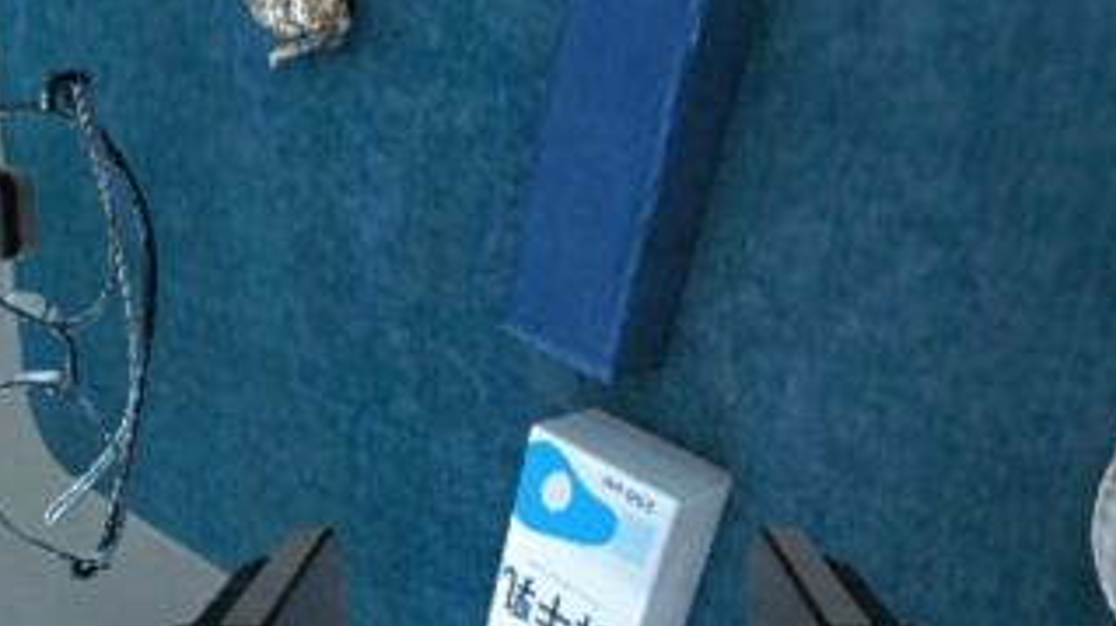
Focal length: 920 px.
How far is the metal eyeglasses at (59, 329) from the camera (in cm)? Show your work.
True size ≈ 12.6 cm
Edges: (41, 104), (79, 579)
Size in pixels = √((79 - 41)² + (579 - 104)²) = 477 px
Depth = focal length × true size / size in pixels = 920 × 12.6 / 477 = 24.3 cm
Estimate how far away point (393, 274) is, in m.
0.425
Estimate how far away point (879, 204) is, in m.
0.282
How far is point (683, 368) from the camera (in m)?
0.336
